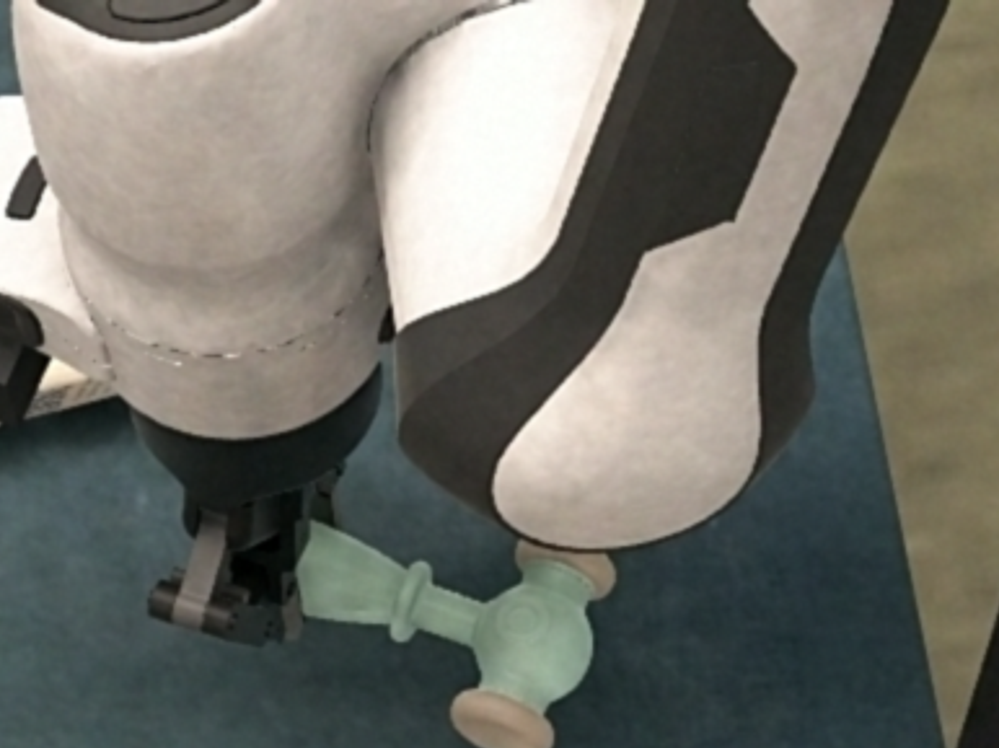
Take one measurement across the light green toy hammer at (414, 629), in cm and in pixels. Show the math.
Actual span ≈ 9.5 cm
Edge pixels: (303, 608), (589, 662)
Span in the image = sqrt((589 - 303)^2 + (662 - 608)^2) = 291 px
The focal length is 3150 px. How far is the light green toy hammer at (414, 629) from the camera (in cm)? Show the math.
Distance = focal length * actual span / span in the image = 3150 * 9.5 / 291 = 102.8 cm
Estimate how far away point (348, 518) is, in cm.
109.9
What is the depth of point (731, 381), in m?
0.72
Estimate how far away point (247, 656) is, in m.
1.08
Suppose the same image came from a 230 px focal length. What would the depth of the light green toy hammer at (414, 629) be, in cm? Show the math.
Distance = focal length * actual span / span in the image = 230 * 9.5 / 291 = 7.5 cm
